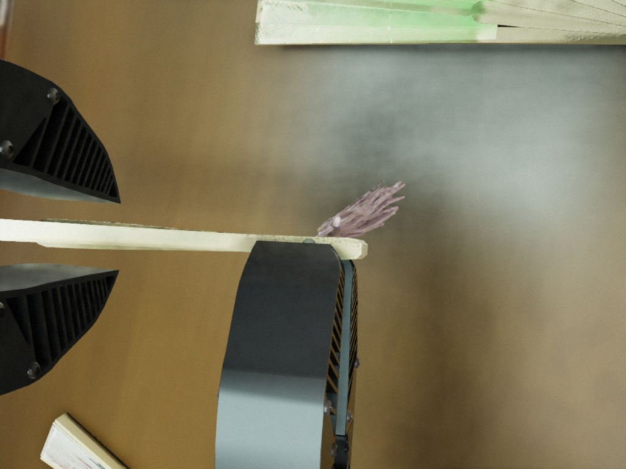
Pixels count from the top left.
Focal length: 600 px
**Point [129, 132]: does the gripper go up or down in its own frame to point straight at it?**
Up.

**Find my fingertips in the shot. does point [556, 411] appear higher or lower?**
Lower.

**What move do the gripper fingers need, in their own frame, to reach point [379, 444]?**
8.8 centimetres to the right; 11.7 centimetres down; 17.8 centimetres forward.

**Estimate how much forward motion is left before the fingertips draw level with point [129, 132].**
About 17.3 centimetres.

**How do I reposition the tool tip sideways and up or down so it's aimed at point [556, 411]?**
17.8 centimetres to the right; 8.7 centimetres down.

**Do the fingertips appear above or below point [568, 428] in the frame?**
Above.

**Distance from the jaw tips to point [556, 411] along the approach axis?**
About 14.7 centimetres.

